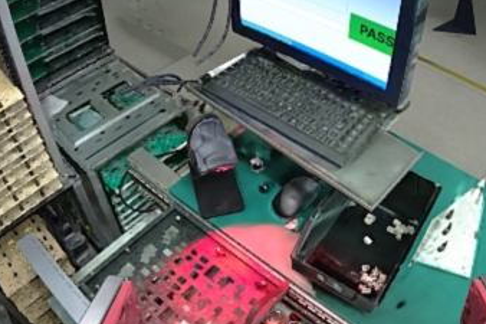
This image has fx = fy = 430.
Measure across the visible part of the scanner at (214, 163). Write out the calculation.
Real size ≈ 7.5 cm
Opposite edges: (190, 169), (238, 159)
Size in the image = √((238 − 190)² + (169 − 159)²) = 49 px
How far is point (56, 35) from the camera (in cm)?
104.6
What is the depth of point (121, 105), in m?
1.14
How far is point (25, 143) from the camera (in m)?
0.69
